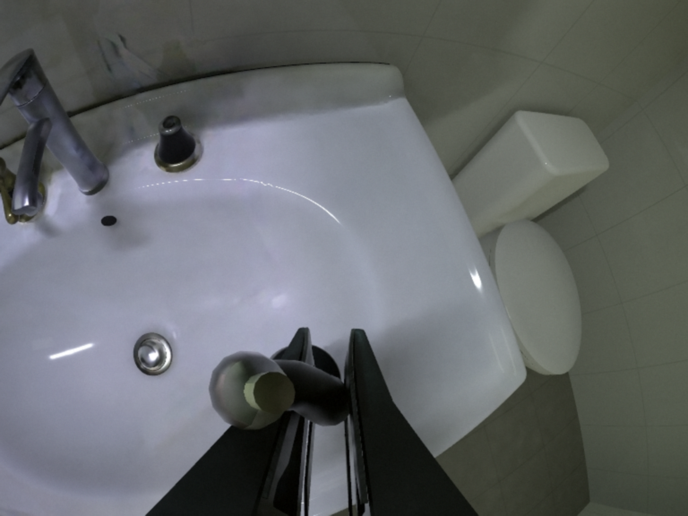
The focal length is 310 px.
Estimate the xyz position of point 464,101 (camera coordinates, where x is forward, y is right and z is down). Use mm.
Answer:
(543, 240, -312)

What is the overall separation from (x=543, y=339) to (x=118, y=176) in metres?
1.00

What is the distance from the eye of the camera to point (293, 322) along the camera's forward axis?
387 millimetres

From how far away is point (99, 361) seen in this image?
346 mm

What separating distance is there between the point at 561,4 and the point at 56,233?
0.81m

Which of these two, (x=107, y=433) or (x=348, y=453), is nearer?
(x=348, y=453)

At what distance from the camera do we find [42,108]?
6.25 inches

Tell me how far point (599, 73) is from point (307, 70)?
72.9 cm

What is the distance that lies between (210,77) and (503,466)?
1.57 m

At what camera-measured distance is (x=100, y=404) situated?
31.6 cm

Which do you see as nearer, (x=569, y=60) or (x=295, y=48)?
(x=295, y=48)

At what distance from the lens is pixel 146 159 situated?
0.32 m

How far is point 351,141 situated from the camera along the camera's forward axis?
38.5 cm

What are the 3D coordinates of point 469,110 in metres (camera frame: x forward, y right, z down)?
(0.578, 0.266, -0.311)

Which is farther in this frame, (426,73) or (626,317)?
(626,317)

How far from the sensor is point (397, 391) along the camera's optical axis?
0.30m

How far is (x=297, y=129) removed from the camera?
37.3cm
